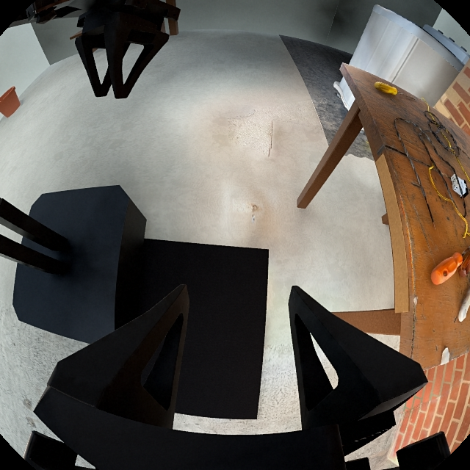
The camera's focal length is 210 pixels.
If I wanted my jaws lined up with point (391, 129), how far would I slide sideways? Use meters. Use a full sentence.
The side offset from the fingertips to point (391, 129) works out to 0.295 m to the right.
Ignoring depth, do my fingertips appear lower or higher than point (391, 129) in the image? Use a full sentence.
The fingertips are lower in the image.
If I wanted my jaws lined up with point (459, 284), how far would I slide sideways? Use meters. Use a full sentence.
The side offset from the fingertips to point (459, 284) works out to 0.356 m to the right.
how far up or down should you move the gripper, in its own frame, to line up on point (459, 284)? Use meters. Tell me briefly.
Shift 0.084 m down.
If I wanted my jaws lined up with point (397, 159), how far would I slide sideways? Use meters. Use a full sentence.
The side offset from the fingertips to point (397, 159) works out to 0.265 m to the right.
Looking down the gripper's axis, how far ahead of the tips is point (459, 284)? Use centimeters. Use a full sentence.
The forward distance from the fingertips along the approach axis to point (459, 284) is 5.8 cm.
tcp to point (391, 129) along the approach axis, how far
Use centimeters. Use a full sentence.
Depth-wise, along the approach, point (391, 129) lies in front of the fingers by 27.8 cm.
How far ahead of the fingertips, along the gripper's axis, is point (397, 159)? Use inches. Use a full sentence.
Point (397, 159) lies ahead of the gripper tips, along the gripper axis, by 8.5 in.
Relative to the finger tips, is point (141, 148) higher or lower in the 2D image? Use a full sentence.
In the 2D image, point (141, 148) appears higher than the finger tips.
